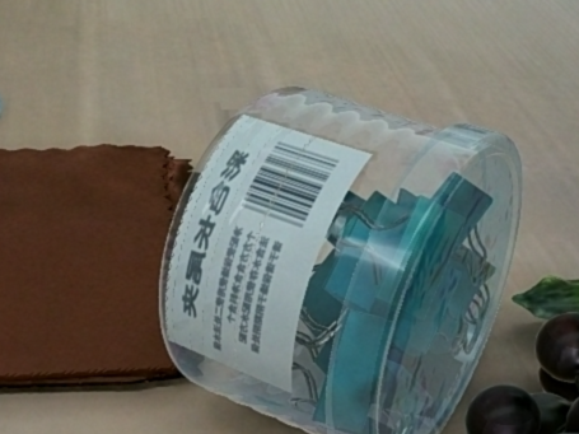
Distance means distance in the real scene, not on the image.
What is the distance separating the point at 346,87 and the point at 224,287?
0.918ft

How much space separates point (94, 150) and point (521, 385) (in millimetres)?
207

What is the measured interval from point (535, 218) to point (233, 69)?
0.190 m

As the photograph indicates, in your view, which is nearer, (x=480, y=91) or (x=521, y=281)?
(x=521, y=281)

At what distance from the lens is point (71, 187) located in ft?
1.317

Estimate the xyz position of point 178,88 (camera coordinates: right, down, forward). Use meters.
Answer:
(-0.055, -0.064, 0.504)

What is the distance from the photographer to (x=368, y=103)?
0.502 meters

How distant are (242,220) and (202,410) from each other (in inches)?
3.22

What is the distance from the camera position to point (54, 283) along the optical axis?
0.347 m

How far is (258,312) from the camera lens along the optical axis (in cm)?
25.1

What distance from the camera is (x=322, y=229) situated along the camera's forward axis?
245mm

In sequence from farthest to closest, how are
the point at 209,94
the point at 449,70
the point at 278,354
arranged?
the point at 449,70, the point at 209,94, the point at 278,354

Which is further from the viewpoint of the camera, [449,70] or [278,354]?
[449,70]

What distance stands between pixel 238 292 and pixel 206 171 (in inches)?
1.32

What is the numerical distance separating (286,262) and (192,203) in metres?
0.032

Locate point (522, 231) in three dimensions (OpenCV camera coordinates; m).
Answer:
(0.096, 0.006, 0.407)

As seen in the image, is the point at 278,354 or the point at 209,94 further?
the point at 209,94

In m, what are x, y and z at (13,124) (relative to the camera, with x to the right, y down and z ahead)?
(-0.126, -0.042, 0.461)

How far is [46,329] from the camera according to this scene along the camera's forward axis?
12.81 inches

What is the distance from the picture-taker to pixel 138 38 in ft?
1.820

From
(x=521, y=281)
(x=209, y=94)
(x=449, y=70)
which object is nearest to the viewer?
(x=521, y=281)

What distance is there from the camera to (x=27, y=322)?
0.328 metres

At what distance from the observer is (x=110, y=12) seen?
586mm
